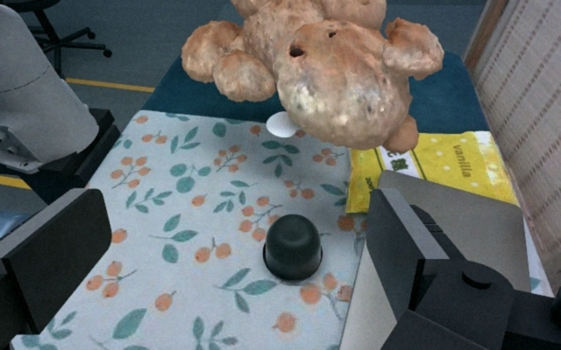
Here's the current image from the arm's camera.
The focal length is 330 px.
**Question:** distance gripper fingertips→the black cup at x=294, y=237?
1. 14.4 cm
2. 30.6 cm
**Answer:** 2. 30.6 cm

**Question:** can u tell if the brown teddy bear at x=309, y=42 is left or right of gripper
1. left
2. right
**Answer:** 2. right

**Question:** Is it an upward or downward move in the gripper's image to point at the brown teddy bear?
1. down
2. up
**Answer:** 2. up

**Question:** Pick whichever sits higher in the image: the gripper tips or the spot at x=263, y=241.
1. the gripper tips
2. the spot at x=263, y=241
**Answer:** 1. the gripper tips

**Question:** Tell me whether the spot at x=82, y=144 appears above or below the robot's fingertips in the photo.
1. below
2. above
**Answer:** 2. above

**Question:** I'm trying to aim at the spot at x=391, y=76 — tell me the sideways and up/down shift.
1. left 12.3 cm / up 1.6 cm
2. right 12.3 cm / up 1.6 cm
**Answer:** 2. right 12.3 cm / up 1.6 cm

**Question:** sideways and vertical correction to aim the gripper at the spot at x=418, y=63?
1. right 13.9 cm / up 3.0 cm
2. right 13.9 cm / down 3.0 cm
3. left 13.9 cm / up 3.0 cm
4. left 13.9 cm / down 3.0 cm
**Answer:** 1. right 13.9 cm / up 3.0 cm

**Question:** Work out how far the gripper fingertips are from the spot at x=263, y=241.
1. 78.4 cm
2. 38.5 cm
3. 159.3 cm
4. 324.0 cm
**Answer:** 2. 38.5 cm

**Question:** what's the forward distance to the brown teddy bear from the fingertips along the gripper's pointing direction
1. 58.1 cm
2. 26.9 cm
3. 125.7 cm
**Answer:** 2. 26.9 cm

